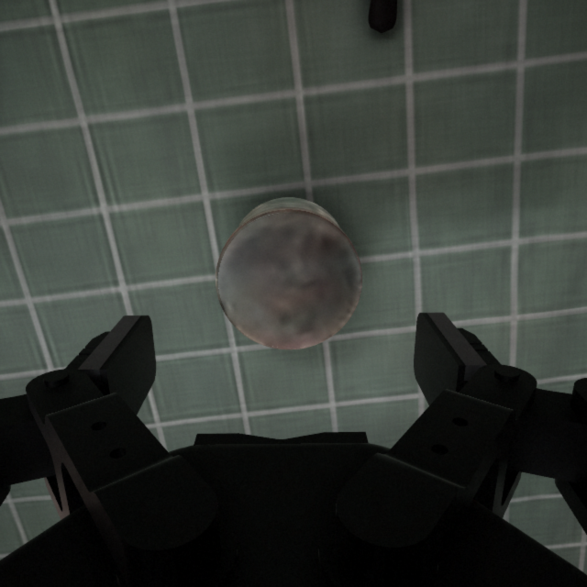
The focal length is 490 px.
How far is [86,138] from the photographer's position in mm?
216

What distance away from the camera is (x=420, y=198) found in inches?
8.88

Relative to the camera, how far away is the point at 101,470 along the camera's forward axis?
0.070 meters

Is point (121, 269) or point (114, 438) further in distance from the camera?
point (121, 269)

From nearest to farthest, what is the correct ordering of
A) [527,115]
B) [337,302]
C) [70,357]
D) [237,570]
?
[237,570] < [337,302] < [527,115] < [70,357]

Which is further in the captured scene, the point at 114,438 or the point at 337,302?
the point at 337,302

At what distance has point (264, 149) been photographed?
8.58 inches

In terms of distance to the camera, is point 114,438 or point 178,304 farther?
point 178,304

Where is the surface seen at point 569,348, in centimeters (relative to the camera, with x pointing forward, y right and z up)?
(25.1, 14.1, -2.8)

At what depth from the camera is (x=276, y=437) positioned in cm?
26.7

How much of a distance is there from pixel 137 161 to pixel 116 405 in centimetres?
15.9

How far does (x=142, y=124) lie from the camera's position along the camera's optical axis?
0.214m

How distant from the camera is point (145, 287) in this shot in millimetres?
238

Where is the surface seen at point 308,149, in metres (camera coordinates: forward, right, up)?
(0.218, 0.007, 0.064)

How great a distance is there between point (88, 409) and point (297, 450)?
0.037m

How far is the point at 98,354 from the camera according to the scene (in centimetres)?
11.9

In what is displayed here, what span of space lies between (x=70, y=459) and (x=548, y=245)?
228 millimetres

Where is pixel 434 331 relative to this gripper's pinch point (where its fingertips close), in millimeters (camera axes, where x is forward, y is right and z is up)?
(-23, 40, 4)

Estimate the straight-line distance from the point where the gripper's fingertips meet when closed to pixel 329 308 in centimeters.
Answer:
4.3

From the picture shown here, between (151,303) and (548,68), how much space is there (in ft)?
0.679

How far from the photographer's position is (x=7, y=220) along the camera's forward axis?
0.227 meters

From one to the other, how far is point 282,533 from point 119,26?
20.8cm

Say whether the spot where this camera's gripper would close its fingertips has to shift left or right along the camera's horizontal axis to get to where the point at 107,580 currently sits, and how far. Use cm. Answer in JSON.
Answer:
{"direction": "left", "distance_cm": 2.0}

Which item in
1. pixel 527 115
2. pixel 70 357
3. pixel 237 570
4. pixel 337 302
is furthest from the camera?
pixel 70 357

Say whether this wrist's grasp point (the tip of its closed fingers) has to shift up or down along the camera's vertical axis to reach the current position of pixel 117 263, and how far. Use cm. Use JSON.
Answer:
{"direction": "up", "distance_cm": 2.8}

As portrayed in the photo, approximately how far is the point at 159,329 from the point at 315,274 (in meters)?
0.097

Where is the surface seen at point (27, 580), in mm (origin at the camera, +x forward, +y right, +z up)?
(60, -33, -35)
